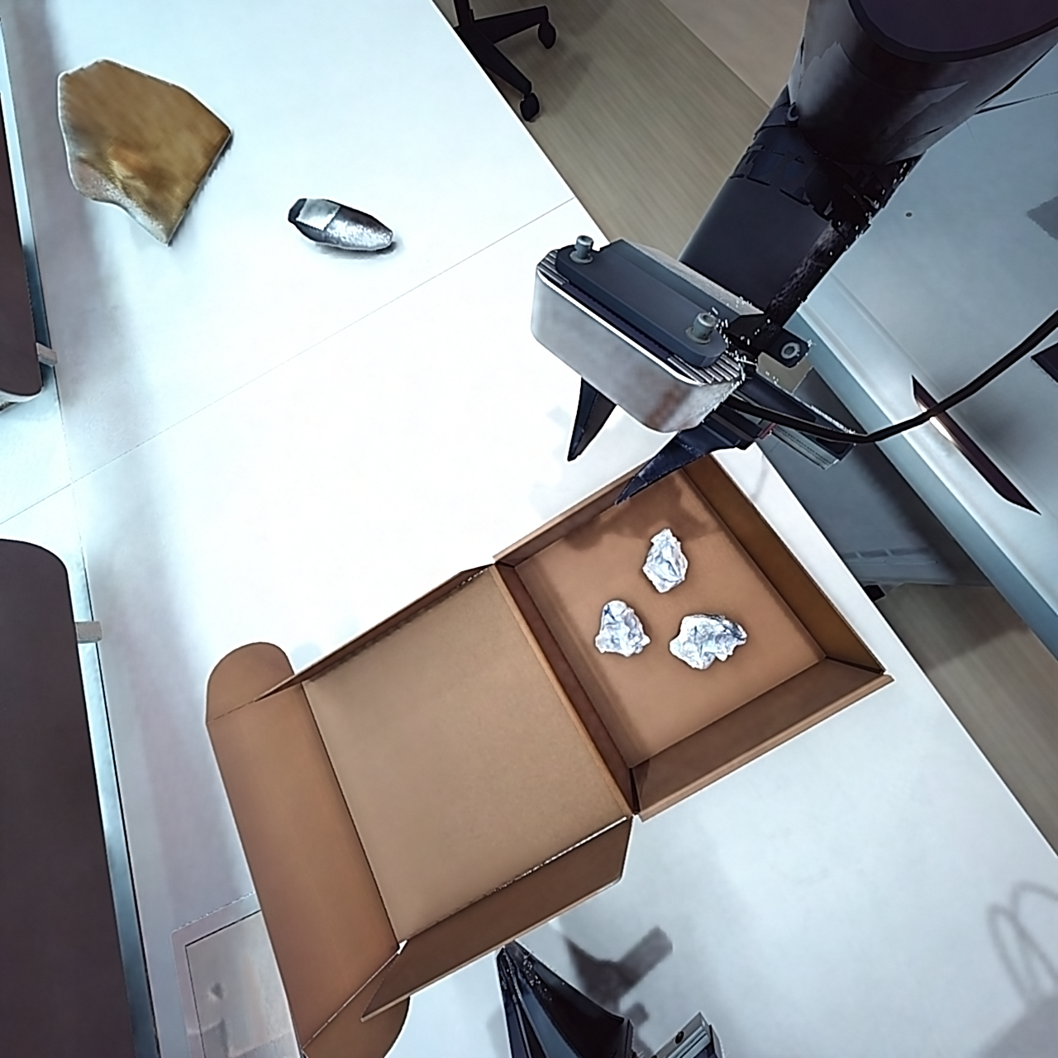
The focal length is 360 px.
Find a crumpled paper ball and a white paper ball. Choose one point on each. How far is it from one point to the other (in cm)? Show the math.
Crumpled paper ball: pixel (693, 640), depth ~ 28.9 cm
White paper ball: pixel (629, 634), depth ~ 28.7 cm
Offset across the image ~ 5.2 cm
Depth offset = 28.9 - 28.7 = 0.2 cm
Total distance = sqrt(offset across the image**2 + depth offset**2) = sqrt(5.2**2 + 0.2**2) = 5.2 cm
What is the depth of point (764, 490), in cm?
31.9
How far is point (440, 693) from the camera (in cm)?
26.9
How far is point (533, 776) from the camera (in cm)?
24.8
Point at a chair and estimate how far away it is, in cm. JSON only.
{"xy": [519, 79], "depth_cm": 135.0}
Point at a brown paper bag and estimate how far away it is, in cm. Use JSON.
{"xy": [160, 158], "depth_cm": 48.9}
